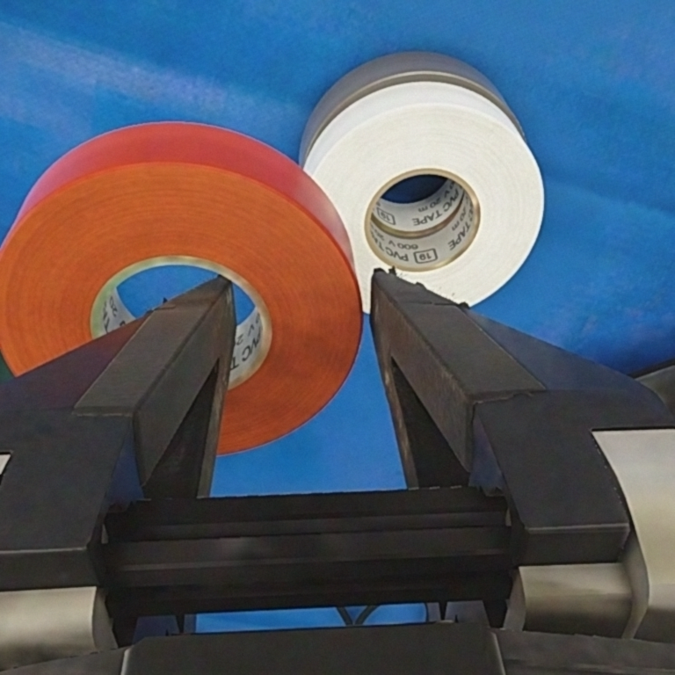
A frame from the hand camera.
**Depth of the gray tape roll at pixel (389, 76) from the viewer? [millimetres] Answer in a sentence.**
The camera is 217 mm from the gray tape roll at pixel (389, 76).

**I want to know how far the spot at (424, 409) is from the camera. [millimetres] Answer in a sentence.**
I'd estimate 139 mm.

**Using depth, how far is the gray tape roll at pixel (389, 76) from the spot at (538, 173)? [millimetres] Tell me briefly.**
Somewhere around 52 mm.

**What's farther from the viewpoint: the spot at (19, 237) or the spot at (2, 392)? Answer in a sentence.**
That's the spot at (19, 237).

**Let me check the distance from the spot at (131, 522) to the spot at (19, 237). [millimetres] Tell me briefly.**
Somewhere around 72 mm.

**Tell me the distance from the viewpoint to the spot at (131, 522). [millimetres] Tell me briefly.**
Estimated at 88 mm.

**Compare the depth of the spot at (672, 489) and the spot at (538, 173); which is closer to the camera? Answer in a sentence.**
The spot at (672, 489) is nearer the lens.

